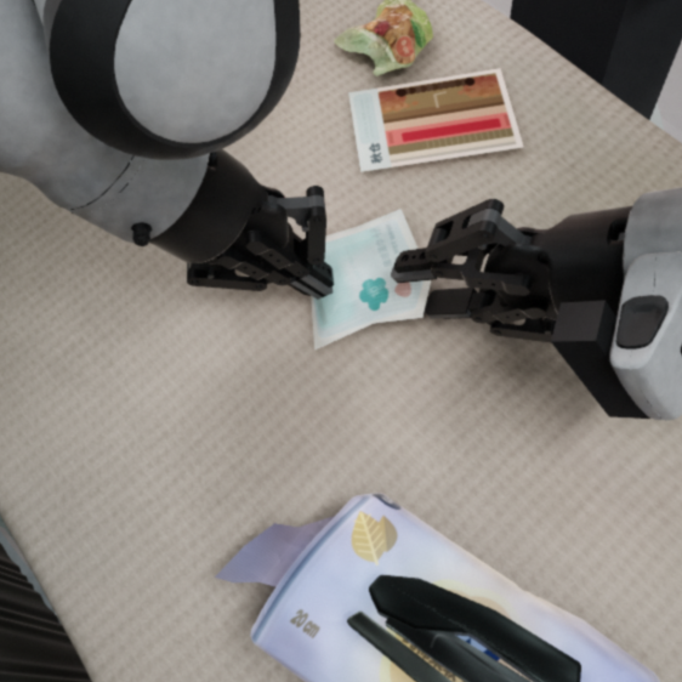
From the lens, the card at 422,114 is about 0.673 meters away.
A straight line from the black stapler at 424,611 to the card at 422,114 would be 0.439 meters long.
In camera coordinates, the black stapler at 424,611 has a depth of 0.403 meters.
